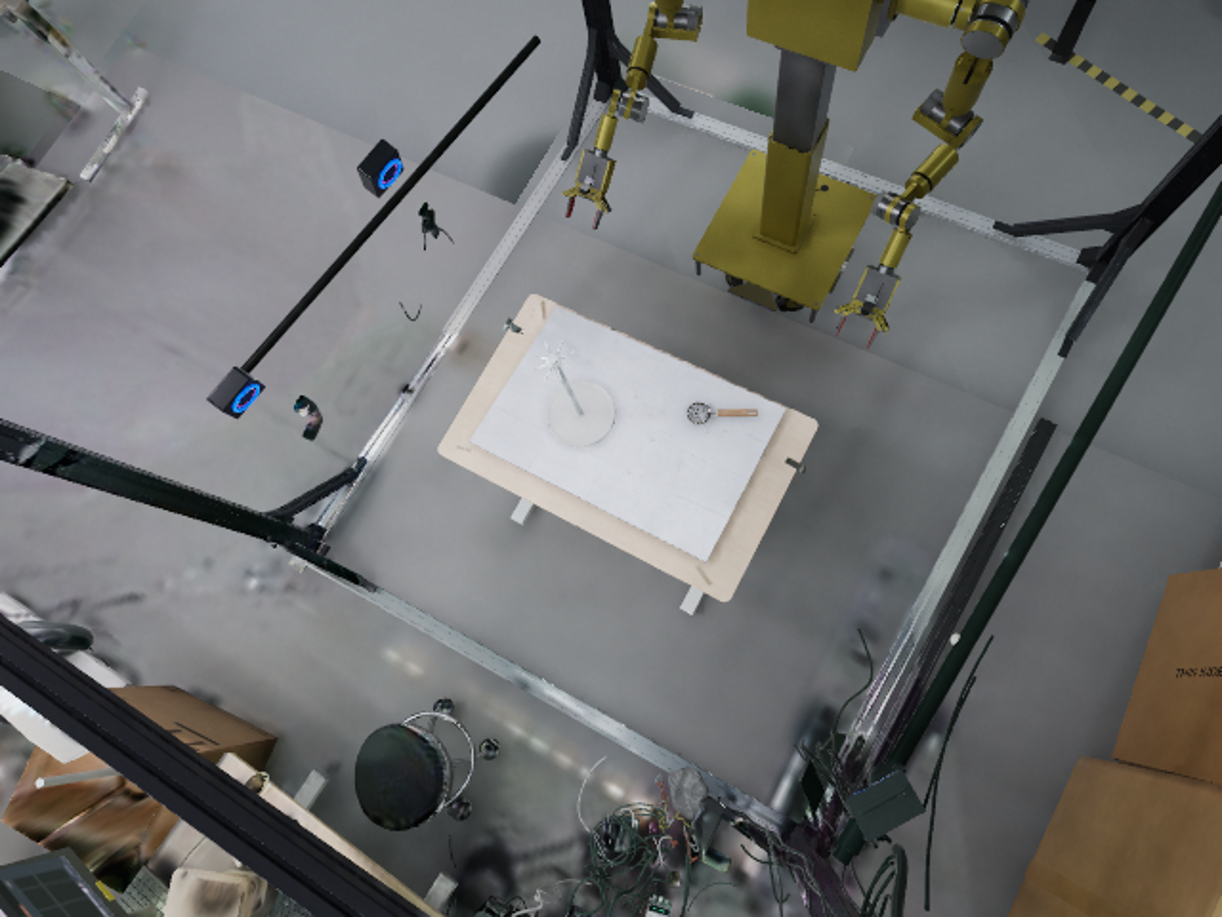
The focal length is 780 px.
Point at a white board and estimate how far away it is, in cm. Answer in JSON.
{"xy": [688, 465], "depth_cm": 226.8}
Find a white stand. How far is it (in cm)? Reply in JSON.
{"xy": [581, 426], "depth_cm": 233.3}
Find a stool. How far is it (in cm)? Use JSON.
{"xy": [409, 799], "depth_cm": 229.8}
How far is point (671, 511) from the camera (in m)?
2.24
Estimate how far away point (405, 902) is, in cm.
71.2
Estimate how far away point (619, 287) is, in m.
3.15
